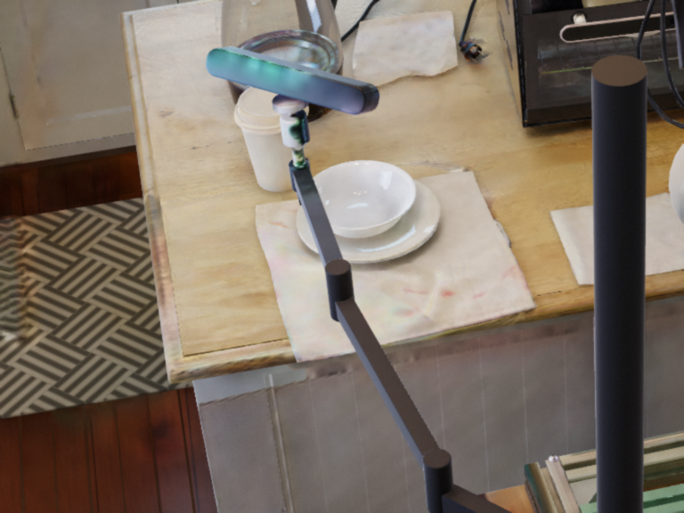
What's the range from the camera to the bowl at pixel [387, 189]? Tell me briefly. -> Estimated at 2.38 metres.
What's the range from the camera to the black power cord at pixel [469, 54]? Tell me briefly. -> Estimated at 2.61 metres.
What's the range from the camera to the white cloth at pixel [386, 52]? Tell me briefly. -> Estimated at 2.65 metres.
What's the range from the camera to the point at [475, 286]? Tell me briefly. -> Estimated at 2.25 metres.
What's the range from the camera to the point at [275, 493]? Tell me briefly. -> Estimated at 2.37 metres.
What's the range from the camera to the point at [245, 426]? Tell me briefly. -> Estimated at 2.29 metres.
